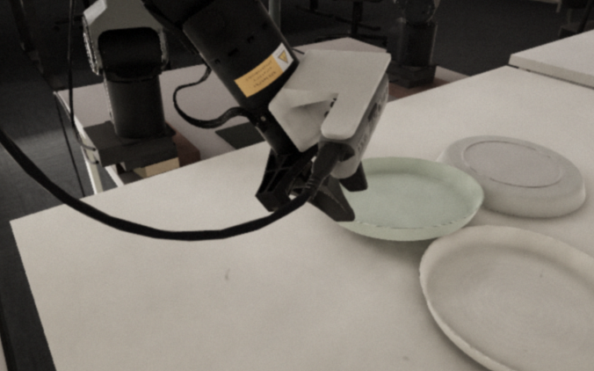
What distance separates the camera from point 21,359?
117.4 centimetres

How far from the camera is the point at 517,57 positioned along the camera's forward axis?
1060mm

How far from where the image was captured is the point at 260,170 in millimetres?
596

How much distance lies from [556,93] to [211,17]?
804 mm

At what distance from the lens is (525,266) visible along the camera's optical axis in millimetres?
438

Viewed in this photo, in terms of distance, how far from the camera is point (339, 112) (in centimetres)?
27.0

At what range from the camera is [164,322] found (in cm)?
37.8

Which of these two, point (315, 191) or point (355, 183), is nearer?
point (315, 191)

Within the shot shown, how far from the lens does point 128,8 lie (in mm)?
537

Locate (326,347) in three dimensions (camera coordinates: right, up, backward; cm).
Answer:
(2.4, -13.3, -35.9)

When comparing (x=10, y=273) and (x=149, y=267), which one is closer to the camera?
(x=149, y=267)

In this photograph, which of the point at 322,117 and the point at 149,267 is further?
the point at 149,267

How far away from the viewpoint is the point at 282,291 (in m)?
0.410

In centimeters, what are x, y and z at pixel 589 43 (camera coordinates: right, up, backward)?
(76.8, 37.3, -116.1)

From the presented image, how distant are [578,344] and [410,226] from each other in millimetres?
173

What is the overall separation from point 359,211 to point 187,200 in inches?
8.22

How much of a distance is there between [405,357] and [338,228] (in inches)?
6.74
